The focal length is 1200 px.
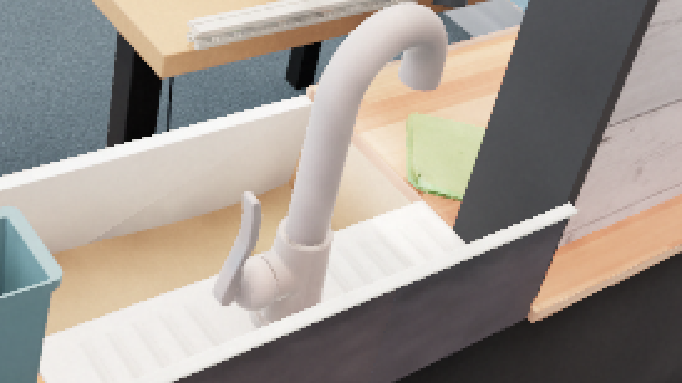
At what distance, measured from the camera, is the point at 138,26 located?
1.053m

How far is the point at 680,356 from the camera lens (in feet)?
3.927

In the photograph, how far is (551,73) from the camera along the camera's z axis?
0.799m

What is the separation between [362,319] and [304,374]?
0.048m

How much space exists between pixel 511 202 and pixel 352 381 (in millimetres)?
184

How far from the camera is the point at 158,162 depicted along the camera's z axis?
97.1 cm

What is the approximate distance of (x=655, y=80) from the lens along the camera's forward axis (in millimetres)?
863

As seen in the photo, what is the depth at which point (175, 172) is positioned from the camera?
991 millimetres

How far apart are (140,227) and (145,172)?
6.1 centimetres

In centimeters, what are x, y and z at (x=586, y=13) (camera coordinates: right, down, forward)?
(15.8, -11.4, 75.9)

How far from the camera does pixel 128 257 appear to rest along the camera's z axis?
0.982 m

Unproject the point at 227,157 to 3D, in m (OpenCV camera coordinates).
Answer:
(-0.095, -0.029, 1.020)

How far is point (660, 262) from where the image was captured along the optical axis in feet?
3.288
